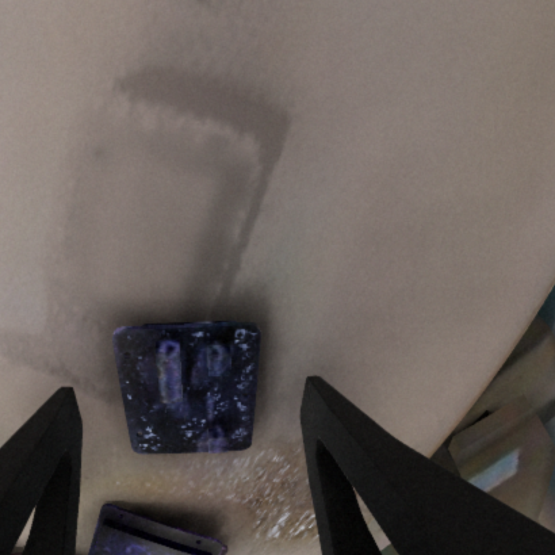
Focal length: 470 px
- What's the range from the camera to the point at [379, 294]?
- 11.1 cm or so.
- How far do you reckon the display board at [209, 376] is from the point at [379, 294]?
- It's about 4.5 cm.
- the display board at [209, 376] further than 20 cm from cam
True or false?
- false
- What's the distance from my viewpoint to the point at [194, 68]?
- It's 7.8 cm away.
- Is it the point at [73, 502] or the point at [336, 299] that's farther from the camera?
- Farther: the point at [336, 299]
